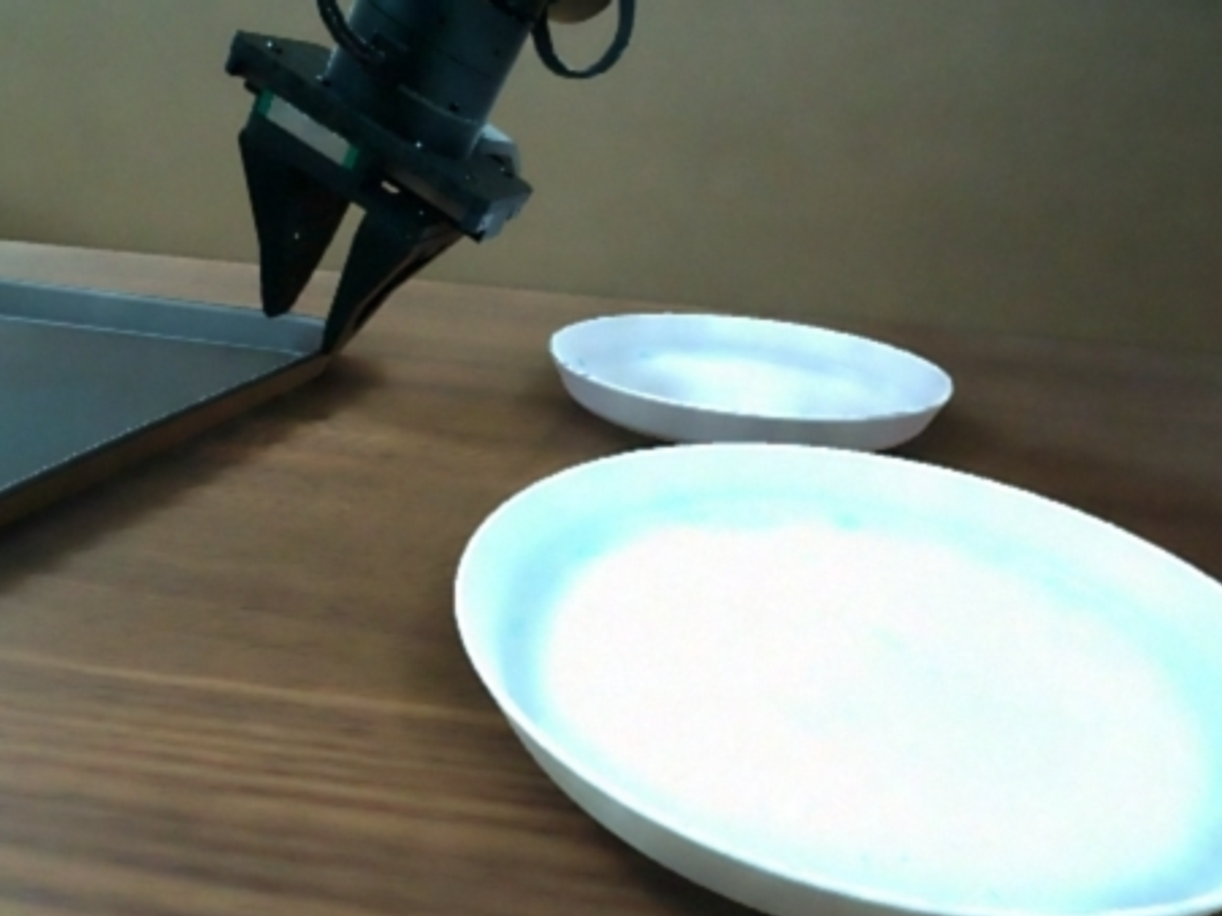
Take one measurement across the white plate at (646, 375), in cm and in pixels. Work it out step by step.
Physical size ≈ 17.7 cm
Opposite edges: (558, 372), (953, 391)
Size in the image = √((953 - 558)² + (391 - 372)²) = 395 px
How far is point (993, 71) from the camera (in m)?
0.583
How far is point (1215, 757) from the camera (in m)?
0.179
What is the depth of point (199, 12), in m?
0.602
